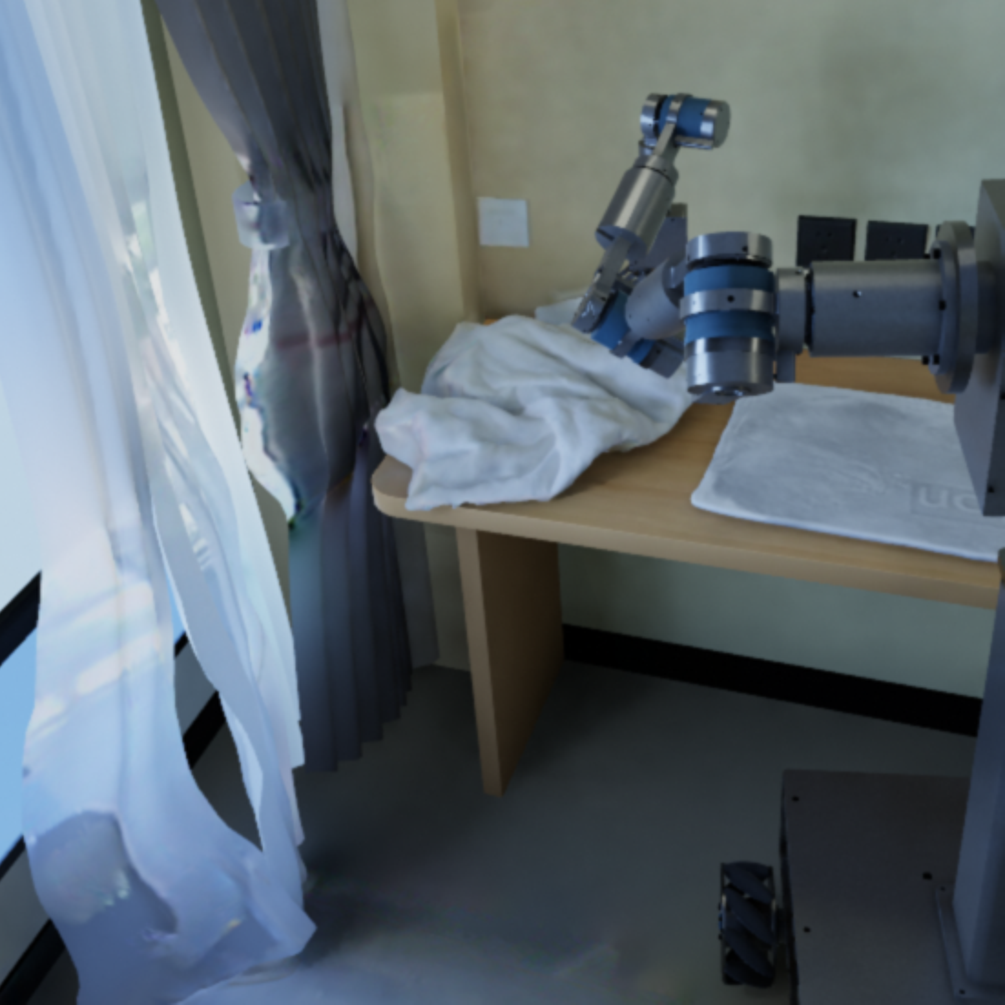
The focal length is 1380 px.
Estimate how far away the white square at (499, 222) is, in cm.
244.4
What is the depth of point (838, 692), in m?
2.583
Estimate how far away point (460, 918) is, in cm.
229.3
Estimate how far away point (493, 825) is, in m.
2.456
